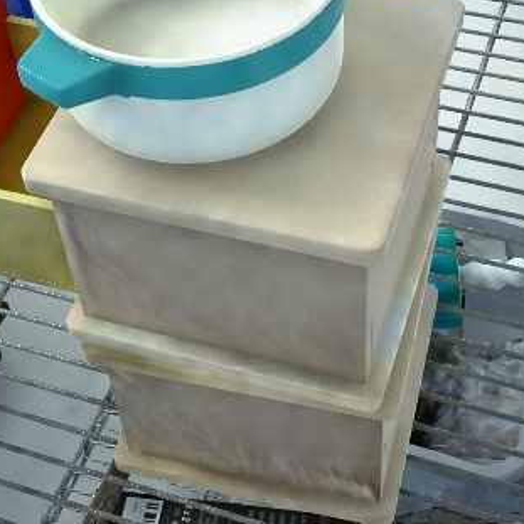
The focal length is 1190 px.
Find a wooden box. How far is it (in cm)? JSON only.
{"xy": [251, 445], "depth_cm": 58.5}
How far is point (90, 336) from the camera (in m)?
0.543
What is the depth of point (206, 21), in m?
0.522
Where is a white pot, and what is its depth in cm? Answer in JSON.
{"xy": [187, 49], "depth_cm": 51.1}
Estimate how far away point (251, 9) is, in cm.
52.6
